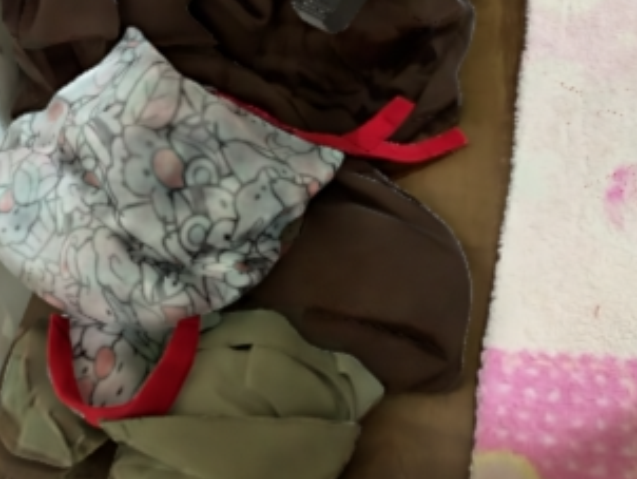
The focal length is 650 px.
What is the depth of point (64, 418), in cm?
30.3
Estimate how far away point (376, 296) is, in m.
0.288
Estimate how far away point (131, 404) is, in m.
0.276
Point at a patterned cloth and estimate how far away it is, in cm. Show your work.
Location: (144, 256)
Edge pixels: (86, 72), (267, 273)
Apparent size = sqrt((267 - 86)**2 + (273 - 72)**2) = 270 px
Actual size ~ 13.1 cm
Depth = focal length * actual size / apparent size = 650 * 13.1 / 270 = 31.5 cm
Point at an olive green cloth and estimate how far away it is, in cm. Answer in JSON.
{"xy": [247, 399], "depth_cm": 27.7}
